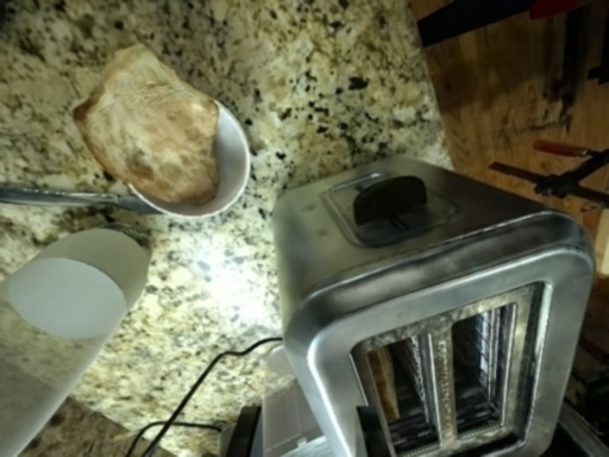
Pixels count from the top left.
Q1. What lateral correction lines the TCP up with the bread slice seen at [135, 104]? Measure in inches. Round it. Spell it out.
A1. Left: five inches.

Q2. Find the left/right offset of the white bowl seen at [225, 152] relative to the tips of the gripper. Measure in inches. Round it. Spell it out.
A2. Left: three inches.

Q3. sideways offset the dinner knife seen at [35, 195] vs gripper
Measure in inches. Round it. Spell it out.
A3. Left: eleven inches.

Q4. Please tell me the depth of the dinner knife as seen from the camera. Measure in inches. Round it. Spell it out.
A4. Ten inches.

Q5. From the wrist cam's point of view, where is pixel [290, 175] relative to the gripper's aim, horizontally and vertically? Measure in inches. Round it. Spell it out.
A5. Left: one inch, up: five inches.

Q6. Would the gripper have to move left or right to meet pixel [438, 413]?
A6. Right.

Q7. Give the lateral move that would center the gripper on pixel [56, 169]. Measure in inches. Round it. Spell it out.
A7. Left: ten inches.

